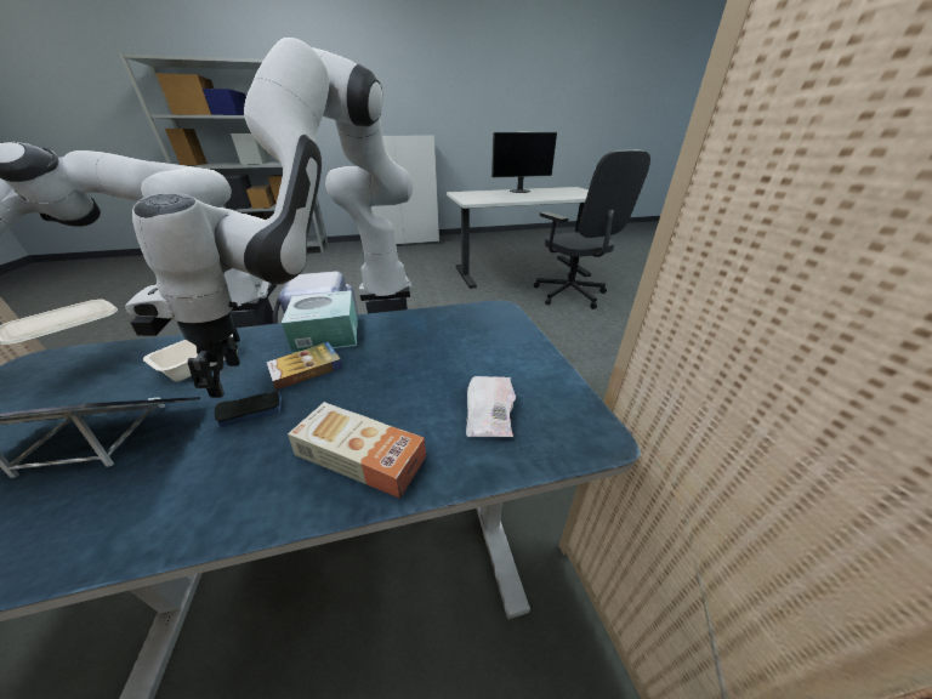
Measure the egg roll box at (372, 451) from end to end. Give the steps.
True span ≈ 22.7 cm
Endpoints: (300, 422), (417, 470)
Span in pixels = √((417 − 300)² + (470 − 422)²) = 126 px
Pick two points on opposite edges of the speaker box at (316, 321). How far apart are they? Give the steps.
True span ≈ 20.2 cm
Endpoints: (282, 325), (356, 317)
Span in pixels = √((356 − 282)² + (325 − 317)²) = 74 px
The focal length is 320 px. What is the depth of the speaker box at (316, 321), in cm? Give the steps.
Distance = focal length × true span / span in pixels = 320 × 20.2 / 74 = 87.4 cm
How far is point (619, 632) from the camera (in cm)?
85.0
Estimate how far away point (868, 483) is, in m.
0.34
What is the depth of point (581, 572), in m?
0.99
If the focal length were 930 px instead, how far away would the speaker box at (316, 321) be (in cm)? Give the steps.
Distance = focal length × true span / span in pixels = 930 × 20.2 / 74 = 253.9 cm
